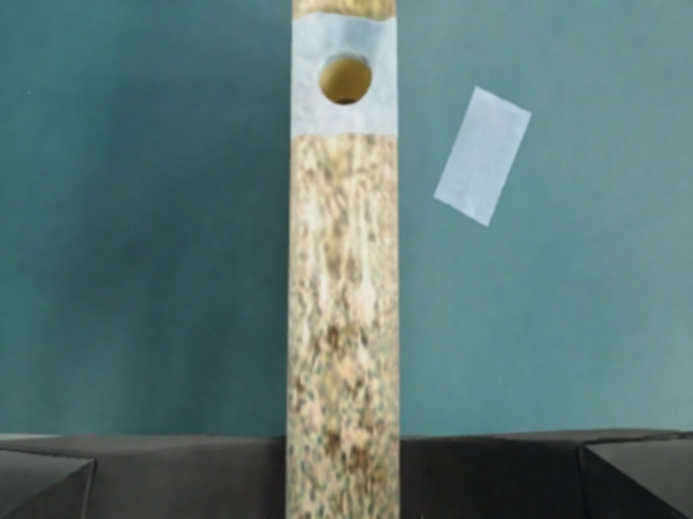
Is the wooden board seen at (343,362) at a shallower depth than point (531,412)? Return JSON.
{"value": true}
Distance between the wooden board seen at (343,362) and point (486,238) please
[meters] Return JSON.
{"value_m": 0.085}
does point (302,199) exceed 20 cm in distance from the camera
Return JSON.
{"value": false}
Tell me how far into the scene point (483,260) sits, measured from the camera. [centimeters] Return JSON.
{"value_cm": 14.5}
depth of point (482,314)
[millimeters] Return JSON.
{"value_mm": 144}
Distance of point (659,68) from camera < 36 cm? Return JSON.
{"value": true}
